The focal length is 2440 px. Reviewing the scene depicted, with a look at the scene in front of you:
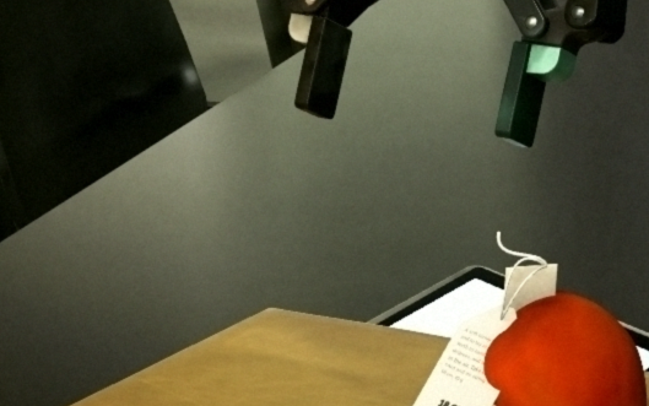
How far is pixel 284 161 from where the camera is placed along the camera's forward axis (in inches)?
98.03

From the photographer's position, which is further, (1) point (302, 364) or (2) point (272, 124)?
(2) point (272, 124)

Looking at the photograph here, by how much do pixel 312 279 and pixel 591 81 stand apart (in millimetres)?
776

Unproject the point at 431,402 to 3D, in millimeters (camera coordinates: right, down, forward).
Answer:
(40, 76, 923)

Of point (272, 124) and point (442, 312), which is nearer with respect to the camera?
point (442, 312)

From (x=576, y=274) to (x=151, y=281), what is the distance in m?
0.366

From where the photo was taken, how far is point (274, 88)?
2803 millimetres

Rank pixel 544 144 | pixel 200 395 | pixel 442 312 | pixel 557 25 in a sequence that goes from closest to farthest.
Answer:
pixel 557 25 < pixel 200 395 < pixel 442 312 < pixel 544 144

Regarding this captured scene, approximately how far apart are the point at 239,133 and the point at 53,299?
22.62 inches

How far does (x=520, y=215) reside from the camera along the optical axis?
2273 millimetres

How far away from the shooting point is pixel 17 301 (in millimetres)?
2075

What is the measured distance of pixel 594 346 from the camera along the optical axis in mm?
912

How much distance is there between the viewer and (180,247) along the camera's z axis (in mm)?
2211

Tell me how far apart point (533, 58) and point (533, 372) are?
119mm

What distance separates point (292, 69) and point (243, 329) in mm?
1763

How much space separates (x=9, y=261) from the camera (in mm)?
2185

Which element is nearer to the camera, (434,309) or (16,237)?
(434,309)

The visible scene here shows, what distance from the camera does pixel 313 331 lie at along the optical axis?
3.739ft

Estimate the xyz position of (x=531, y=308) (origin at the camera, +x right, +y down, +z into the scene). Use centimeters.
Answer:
(7.9, 4.0, 92.5)

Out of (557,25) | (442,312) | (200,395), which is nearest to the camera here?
(557,25)

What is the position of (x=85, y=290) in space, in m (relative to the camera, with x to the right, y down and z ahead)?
(-0.205, 0.075, 2.098)

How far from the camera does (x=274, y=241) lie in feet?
7.282

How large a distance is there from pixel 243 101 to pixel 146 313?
750 mm
